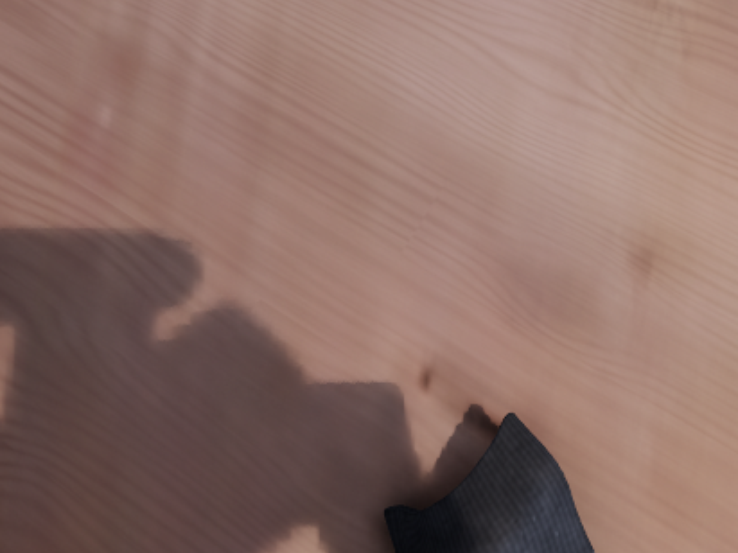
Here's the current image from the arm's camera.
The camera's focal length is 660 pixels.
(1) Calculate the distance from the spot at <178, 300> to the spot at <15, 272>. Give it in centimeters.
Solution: about 6.3 centimetres
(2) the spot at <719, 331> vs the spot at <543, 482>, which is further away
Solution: the spot at <719, 331>
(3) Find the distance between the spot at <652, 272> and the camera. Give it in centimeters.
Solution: about 26.3 centimetres
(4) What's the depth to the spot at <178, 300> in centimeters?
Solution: about 24.2 centimetres
